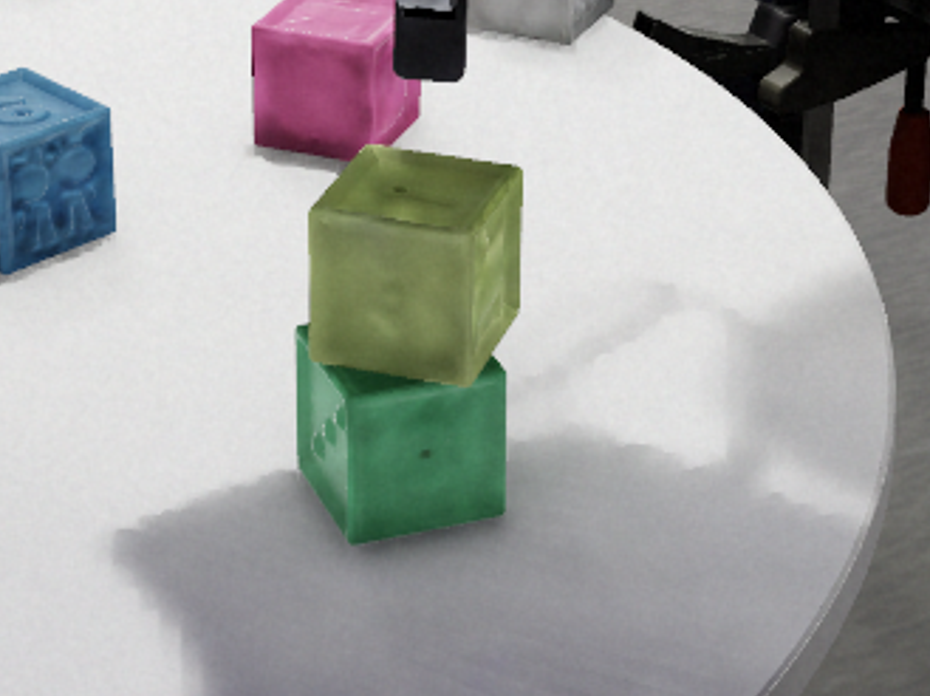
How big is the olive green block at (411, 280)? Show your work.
True size ≈ 7.4 cm
Edges: (398, 375), (429, 152)
Size in the image = √((429 − 398)² + (375 − 152)²) = 225 px
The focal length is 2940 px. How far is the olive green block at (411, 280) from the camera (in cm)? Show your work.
Distance = focal length × true size ÷ size in the image = 2940 × 7.4 ÷ 225 = 96.7 cm
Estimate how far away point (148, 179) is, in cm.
117.9
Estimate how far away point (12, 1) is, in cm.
135.1
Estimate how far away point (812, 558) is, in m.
0.93
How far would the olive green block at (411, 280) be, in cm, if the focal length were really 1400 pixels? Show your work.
Distance = focal length × true size ÷ size in the image = 1400 × 7.4 ÷ 225 = 46.0 cm
